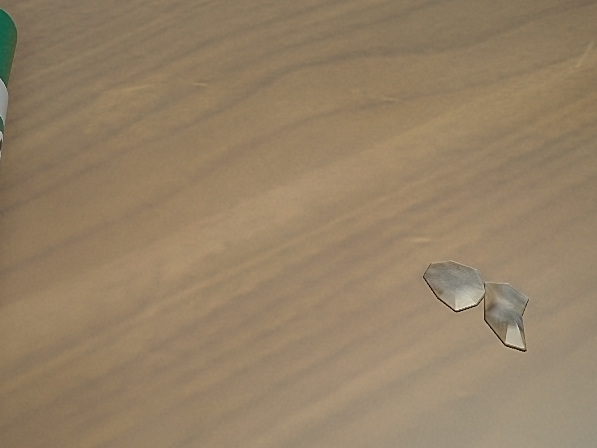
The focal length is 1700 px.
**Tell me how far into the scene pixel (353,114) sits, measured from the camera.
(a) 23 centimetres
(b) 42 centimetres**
(b) 42 centimetres

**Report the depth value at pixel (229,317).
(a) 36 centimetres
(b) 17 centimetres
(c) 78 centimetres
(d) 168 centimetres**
(a) 36 centimetres

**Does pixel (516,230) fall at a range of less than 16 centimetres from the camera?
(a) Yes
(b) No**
(b) No

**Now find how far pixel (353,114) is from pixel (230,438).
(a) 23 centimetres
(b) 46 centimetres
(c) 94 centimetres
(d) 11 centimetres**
(d) 11 centimetres

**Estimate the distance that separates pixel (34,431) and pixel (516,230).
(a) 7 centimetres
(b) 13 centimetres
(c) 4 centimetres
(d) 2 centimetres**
(b) 13 centimetres

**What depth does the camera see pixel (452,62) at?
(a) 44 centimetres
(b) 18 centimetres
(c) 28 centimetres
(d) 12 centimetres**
(a) 44 centimetres

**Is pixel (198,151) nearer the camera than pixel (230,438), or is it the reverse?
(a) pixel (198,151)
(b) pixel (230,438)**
(b) pixel (230,438)

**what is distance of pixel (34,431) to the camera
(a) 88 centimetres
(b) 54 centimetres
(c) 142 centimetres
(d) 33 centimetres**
(d) 33 centimetres

